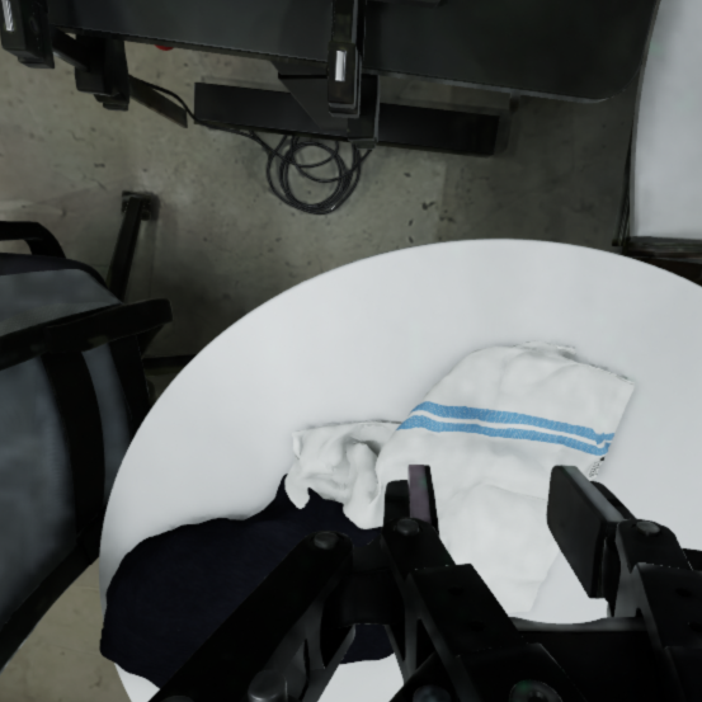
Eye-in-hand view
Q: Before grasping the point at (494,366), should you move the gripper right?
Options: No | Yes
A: Yes
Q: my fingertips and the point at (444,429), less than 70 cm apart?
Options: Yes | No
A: Yes
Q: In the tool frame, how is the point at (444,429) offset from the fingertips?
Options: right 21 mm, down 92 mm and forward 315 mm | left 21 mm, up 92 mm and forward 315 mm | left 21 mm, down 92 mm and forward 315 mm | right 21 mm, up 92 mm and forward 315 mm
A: right 21 mm, down 92 mm and forward 315 mm
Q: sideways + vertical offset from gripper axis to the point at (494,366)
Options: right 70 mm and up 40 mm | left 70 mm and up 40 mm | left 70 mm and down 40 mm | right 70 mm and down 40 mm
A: right 70 mm and down 40 mm
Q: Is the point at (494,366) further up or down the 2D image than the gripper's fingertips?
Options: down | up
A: up
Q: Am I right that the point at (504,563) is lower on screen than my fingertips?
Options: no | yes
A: yes
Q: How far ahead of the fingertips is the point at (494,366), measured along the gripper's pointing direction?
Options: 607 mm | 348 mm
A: 348 mm
